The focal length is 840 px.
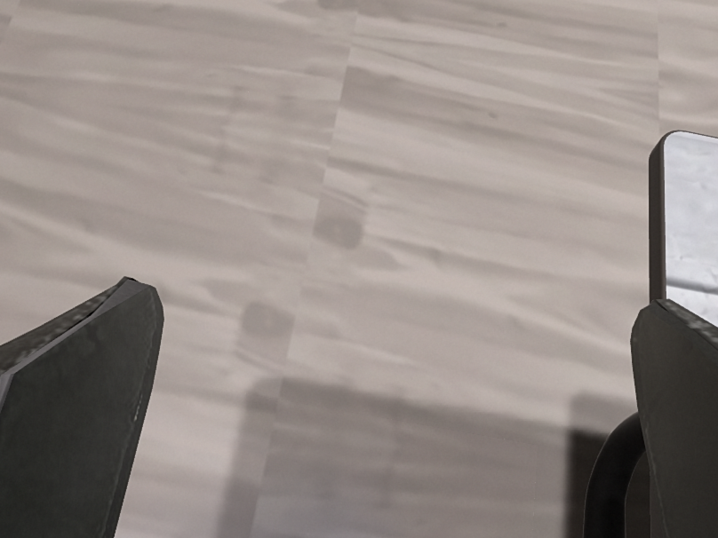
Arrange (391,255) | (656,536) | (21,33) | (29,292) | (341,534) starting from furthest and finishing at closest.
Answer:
1. (21,33)
2. (391,255)
3. (29,292)
4. (341,534)
5. (656,536)

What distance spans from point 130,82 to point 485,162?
1.053ft

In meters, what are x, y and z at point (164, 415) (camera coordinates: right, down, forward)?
(-0.142, 0.107, 0.612)

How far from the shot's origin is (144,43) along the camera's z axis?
76.3 cm

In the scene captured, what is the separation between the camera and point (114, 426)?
0.132m

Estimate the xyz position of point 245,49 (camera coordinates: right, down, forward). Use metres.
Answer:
(-0.104, -0.201, 0.773)

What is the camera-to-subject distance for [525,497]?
61.2cm

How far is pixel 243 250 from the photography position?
679 millimetres

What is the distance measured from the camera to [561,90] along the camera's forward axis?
2.603ft

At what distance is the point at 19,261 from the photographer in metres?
0.654

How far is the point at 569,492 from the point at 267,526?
0.737ft

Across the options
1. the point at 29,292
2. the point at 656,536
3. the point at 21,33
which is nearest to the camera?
the point at 656,536

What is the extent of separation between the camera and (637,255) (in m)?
0.719

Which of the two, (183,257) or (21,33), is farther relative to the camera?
(21,33)

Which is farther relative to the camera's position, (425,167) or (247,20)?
(247,20)

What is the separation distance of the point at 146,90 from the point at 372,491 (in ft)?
1.304

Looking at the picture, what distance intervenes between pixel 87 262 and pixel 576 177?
1.394 feet

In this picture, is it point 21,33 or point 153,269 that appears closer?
point 153,269

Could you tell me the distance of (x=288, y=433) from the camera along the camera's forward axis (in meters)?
0.615

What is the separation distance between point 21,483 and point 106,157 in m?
0.639

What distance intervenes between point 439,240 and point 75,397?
0.600m

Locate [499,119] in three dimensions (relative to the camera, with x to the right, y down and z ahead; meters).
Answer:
(0.130, -0.138, 0.769)

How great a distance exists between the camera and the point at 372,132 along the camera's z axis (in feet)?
2.449
